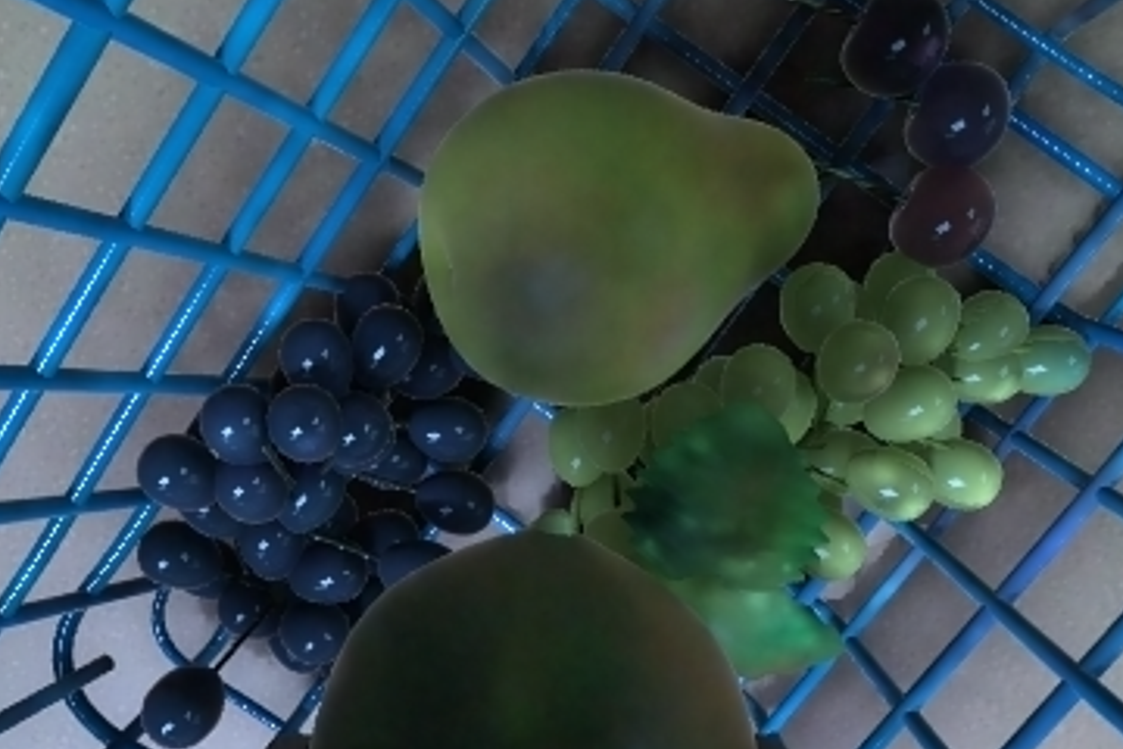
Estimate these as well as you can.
How wide is the green fruit near (616, 207), so I know how far to open the claw? -> 6.8 centimeters.
What's the distance between the cherry near (949, 232) and the green fruit near (616, 207)? -> 8.3 centimeters.
Which of the two, the green fruit near (616, 207) or the cherry near (949, 232), is further from the camera? -> The cherry.
